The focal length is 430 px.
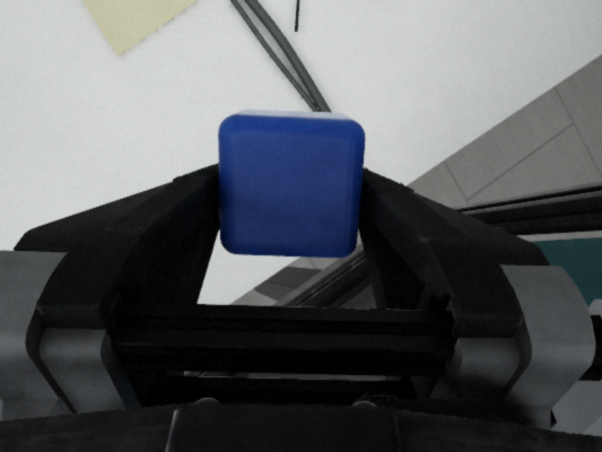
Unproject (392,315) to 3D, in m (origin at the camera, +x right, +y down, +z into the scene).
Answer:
(0.019, 0.018, 0.088)

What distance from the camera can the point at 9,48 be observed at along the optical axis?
0.328m

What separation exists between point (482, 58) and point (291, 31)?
0.204 meters

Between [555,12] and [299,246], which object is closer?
[299,246]

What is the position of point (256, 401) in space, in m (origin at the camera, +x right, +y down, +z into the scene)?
(-0.011, 0.044, 0.108)

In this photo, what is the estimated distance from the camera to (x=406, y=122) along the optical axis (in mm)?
417

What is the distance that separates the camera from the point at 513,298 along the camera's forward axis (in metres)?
0.081

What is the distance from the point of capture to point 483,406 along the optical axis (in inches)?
3.01

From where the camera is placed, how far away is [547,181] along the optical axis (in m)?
1.363

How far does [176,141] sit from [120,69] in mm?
71

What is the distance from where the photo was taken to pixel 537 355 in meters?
0.076

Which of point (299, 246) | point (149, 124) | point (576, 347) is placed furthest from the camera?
point (149, 124)

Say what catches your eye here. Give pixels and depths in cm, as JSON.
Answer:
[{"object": "blue cube", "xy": [286, 161], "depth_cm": 13.2}, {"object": "desk cables", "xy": [280, 41], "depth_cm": 37.9}]

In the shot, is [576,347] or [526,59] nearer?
[576,347]

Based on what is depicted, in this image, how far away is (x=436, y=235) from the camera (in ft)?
0.313

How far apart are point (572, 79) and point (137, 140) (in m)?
1.539

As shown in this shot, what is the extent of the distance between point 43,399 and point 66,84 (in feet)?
1.045

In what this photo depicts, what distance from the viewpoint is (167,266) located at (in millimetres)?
134
